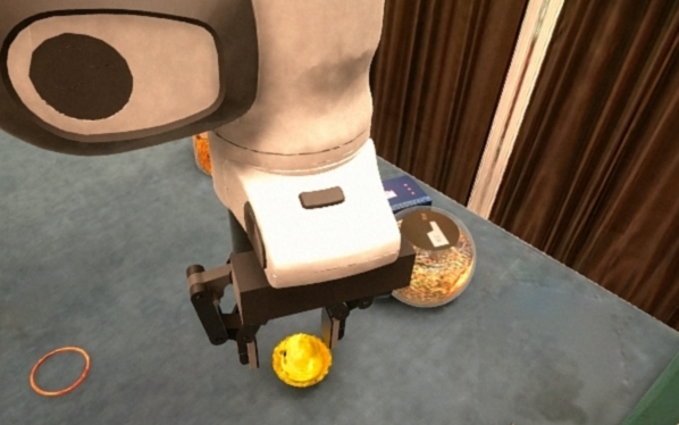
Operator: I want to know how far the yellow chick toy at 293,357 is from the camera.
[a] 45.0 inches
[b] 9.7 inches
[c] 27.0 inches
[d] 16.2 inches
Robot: [d] 16.2 inches
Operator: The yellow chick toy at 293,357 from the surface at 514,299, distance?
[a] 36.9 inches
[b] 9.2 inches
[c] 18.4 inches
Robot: [b] 9.2 inches
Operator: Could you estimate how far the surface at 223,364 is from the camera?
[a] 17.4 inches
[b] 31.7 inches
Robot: [a] 17.4 inches
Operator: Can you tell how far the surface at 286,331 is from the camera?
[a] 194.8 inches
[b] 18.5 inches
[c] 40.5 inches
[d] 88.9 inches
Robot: [b] 18.5 inches
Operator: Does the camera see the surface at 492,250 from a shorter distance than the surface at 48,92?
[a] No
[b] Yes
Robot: [a] No
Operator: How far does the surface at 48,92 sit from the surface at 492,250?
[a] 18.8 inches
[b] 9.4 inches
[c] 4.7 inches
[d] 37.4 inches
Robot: [a] 18.8 inches
